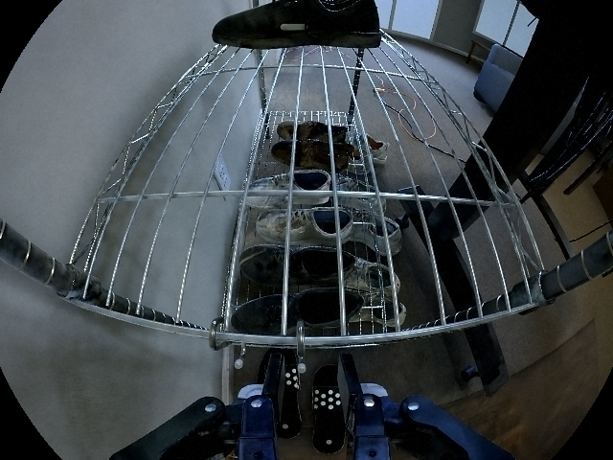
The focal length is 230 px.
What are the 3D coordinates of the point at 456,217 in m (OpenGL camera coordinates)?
(0.109, 0.009, -0.143)

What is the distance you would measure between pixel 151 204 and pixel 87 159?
0.134 m

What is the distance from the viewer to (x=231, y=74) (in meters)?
0.575

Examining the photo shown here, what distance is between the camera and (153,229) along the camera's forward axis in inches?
11.34

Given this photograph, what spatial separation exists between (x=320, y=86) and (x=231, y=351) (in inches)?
61.17

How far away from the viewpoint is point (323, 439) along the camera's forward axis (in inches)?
17.72

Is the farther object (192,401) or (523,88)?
(192,401)

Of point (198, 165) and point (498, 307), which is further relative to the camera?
point (198, 165)

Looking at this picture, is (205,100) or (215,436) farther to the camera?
(205,100)

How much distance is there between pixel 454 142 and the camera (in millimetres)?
1108

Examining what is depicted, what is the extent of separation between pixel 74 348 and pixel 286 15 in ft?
1.712

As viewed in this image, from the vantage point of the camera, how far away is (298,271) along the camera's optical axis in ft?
1.578

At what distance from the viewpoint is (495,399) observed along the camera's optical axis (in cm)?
47.0

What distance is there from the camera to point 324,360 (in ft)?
1.925

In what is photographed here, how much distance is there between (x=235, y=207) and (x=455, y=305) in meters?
0.714

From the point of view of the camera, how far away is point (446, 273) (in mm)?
529

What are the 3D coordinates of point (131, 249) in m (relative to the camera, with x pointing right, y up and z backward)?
(-0.223, -0.025, -0.236)
